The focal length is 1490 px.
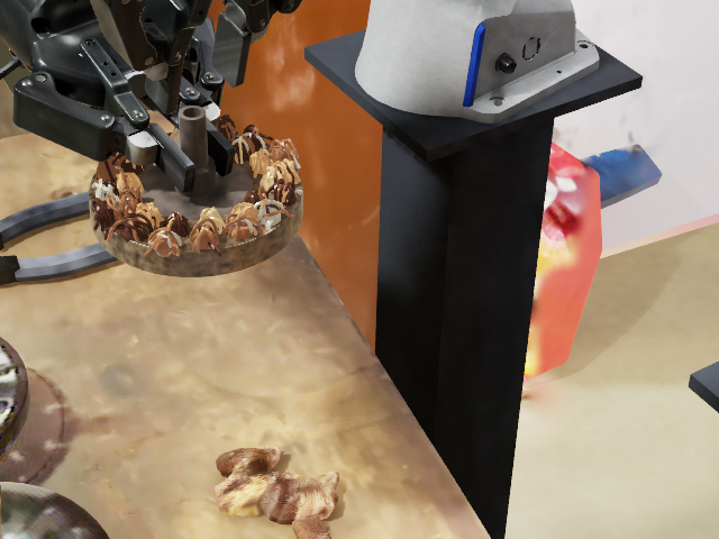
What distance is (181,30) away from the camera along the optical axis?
27.93 inches

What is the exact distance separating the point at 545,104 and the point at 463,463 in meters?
0.462

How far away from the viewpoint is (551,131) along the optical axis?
1.374m

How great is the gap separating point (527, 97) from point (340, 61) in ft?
0.581

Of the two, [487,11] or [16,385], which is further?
[487,11]

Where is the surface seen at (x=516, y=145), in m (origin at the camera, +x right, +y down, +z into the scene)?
(0.143, -0.113, 1.357)

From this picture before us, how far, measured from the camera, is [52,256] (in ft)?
3.595

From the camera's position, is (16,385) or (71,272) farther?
(71,272)

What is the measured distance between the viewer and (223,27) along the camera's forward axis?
76.4cm

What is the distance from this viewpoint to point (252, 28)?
2.449 feet

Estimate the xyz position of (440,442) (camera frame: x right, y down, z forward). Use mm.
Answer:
(85, 181, 1547)

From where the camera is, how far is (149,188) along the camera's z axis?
0.832 m

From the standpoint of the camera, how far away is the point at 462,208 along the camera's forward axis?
1.363m

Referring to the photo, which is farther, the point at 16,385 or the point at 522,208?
the point at 522,208

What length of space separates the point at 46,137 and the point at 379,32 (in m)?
0.506

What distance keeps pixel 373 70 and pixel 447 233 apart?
0.176 metres

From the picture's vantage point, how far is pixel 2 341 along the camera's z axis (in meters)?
0.987
